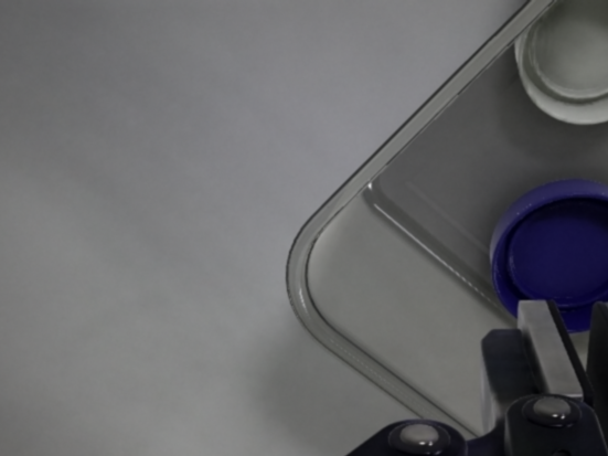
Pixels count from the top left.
The left/right gap between the gripper fingers and the spot at pixel (67, 411) measures 12.8 cm left.
Along the tool axis, the spot at pixel (21, 129) sits beyond the tool tip by 7.4 cm.
From the look of it, the spot at pixel (72, 448) is 27.7 cm from the camera.
In the left-right direction, the spot at pixel (21, 129) is displaced from the claw by 12.2 cm left.
In the wrist camera view, aligning the jaws with the spot at pixel (72, 448) takes a move of 12.9 cm left and 7.5 cm down.
In the wrist camera image, the vertical offset of the spot at pixel (67, 411) from the gripper's pointing line is 6.1 cm down.
Along the tool axis, the spot at pixel (67, 411) sits beyond the tool tip by 8.9 cm.
